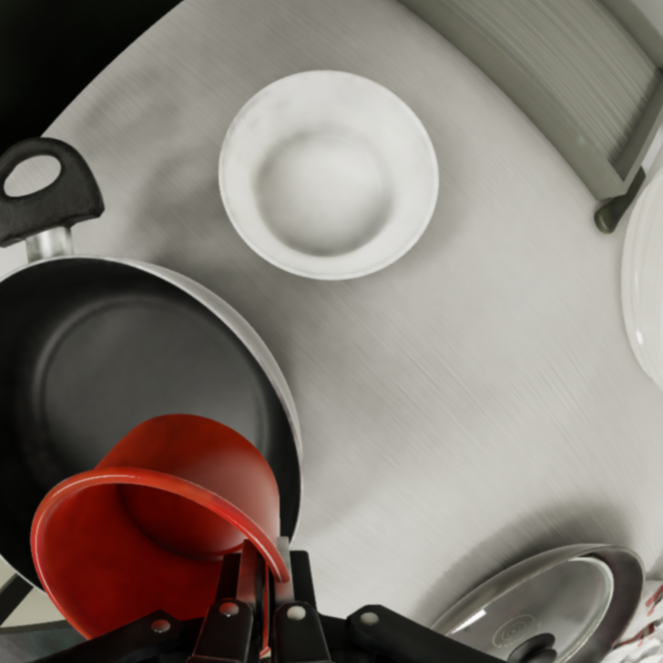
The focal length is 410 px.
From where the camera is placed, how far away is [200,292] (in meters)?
0.204

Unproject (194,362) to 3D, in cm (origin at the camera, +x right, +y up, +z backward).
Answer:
(-10.1, -2.4, -29.1)

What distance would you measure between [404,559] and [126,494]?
264 mm

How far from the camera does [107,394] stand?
0.285 meters

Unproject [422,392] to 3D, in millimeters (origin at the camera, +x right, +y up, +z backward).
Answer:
(71, -48, -316)

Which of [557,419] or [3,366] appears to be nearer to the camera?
[3,366]

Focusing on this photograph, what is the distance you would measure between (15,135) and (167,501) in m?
0.348

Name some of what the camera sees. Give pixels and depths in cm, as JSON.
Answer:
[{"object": "small white bowl", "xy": [303, 135], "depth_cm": 27.5}, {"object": "frying pan", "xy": [630, 596], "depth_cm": 33.5}]

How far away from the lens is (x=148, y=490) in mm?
174

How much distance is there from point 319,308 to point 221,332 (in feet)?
0.240

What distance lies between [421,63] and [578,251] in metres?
0.214

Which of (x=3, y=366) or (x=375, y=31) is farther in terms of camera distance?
(x=375, y=31)

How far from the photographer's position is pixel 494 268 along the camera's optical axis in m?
0.312

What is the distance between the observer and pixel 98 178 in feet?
0.883

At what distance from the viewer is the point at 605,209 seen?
308 mm

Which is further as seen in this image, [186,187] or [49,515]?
[186,187]

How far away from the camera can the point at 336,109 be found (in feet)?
0.825

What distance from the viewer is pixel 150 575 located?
0.501 ft
